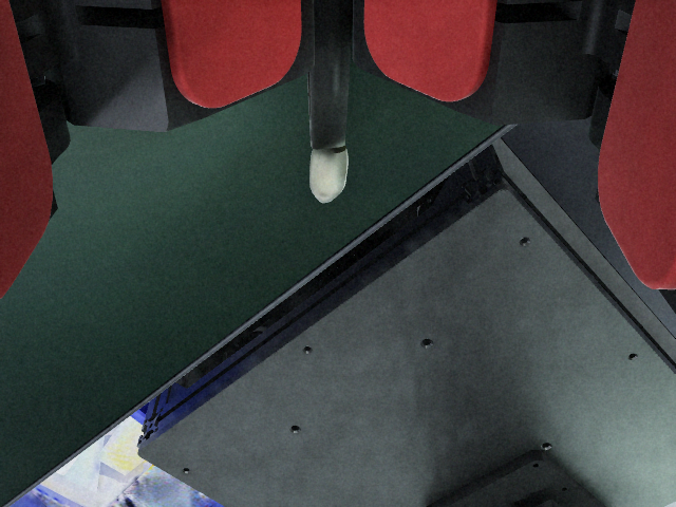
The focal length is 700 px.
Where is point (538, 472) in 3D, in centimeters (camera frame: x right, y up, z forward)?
(23.0, -25.2, 80.5)

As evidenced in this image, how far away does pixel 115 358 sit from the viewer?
258 mm

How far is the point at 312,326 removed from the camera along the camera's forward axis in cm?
69.2

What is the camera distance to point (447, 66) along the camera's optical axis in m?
0.119

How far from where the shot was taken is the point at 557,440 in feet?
2.611

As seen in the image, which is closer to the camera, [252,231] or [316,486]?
[252,231]

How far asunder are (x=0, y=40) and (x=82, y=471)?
1293mm

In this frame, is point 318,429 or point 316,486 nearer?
point 318,429

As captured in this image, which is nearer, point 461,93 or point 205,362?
point 461,93

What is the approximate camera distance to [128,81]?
0.373ft

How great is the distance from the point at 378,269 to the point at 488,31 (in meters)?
0.558

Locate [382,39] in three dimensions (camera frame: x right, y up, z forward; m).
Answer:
(0.008, 0.040, 0.130)

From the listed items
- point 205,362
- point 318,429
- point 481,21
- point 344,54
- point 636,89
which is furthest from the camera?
point 205,362

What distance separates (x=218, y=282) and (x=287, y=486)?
2.155ft

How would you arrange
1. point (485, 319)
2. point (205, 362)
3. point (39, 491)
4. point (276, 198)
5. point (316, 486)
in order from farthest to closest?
point (39, 491) → point (205, 362) → point (316, 486) → point (485, 319) → point (276, 198)

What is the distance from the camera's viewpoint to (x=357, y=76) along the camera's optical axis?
0.646ft

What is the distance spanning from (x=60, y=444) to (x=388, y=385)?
489 mm

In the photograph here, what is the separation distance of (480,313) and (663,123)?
624mm

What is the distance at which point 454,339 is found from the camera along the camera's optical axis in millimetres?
704

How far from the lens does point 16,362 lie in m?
0.259

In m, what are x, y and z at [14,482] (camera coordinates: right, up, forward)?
(-0.138, -0.098, 0.299)

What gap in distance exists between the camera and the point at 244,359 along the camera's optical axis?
75.1cm

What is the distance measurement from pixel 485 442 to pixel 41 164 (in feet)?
2.528
